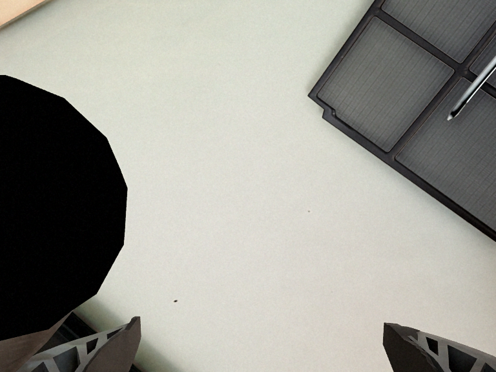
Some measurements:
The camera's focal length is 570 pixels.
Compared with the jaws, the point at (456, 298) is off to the right.
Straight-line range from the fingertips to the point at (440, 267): 23.5 cm.
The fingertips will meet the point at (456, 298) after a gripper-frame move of 13.6 cm to the right, 7.8 cm down and 18.7 cm forward.
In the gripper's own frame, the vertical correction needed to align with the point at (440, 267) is 5.8 cm down.
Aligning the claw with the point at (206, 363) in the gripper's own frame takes 3.8 cm to the left and 16.1 cm down.
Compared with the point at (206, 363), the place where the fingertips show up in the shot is higher.
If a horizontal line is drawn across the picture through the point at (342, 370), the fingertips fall above it.
